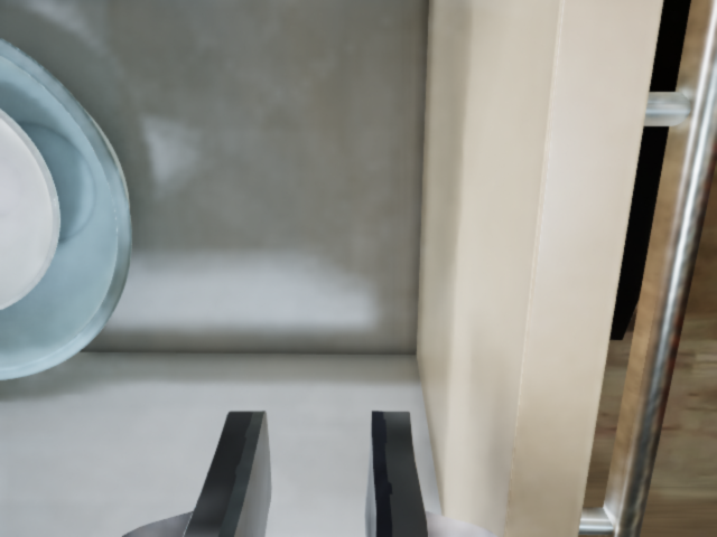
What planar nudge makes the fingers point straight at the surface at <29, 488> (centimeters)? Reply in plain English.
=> 15 cm left and 11 cm down, then it's aligned.
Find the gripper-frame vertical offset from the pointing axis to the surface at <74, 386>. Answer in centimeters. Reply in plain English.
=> The gripper's vertical error to the surface at <74, 386>, expressed in its own frame, is 11 cm down.
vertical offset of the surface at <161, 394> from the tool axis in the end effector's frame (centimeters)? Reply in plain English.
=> In the gripper's frame, the vertical correction needed to align with the surface at <161, 394> is 11 cm down.
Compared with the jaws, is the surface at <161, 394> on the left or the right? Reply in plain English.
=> Pretty sure it's left.
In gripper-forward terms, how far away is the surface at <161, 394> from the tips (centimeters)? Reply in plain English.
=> Estimated 20 cm.
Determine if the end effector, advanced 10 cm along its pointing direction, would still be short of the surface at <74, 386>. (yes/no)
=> Yes
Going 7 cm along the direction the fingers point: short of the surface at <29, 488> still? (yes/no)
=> Yes
